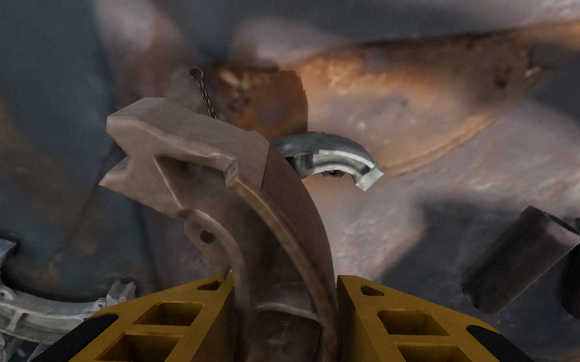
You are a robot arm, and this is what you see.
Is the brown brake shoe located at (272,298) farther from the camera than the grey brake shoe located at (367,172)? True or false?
False.
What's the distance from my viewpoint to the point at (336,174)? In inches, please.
Approximately 7.5 inches.
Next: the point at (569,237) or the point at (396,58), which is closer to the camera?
I'd say the point at (396,58).
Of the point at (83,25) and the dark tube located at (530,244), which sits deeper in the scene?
Farther: the dark tube located at (530,244)
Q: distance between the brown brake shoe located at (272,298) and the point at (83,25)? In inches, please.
Around 7.0 inches.
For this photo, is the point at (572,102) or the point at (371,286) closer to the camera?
Pretty sure it's the point at (371,286).
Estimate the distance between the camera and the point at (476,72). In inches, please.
Somewhere near 6.9 inches.
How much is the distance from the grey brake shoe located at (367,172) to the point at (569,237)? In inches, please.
Estimated: 5.5 inches.
